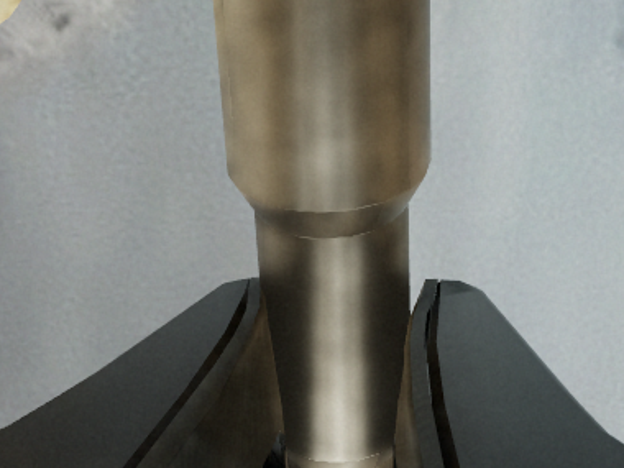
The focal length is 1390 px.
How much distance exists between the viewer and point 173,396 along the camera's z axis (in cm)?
7.4

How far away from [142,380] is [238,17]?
0.075 feet

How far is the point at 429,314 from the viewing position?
3.73 inches

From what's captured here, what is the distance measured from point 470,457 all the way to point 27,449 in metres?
0.021

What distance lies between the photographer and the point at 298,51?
8.4cm

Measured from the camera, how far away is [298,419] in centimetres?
10.1

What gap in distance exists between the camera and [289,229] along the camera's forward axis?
0.303 ft

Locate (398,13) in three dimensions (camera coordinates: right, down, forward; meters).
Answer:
(0.005, -0.013, 0.084)

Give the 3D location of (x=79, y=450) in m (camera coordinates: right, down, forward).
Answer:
(-0.011, 0.010, 0.066)

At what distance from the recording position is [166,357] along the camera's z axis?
8.2 cm

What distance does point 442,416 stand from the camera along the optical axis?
0.072m

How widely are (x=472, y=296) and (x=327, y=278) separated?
0.037 feet

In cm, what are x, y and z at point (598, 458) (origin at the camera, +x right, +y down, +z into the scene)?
(1.3, 1.0, 6.4)

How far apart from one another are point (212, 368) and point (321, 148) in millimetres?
16

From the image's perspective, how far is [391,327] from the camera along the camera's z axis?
98mm

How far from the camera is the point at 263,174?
0.089 meters
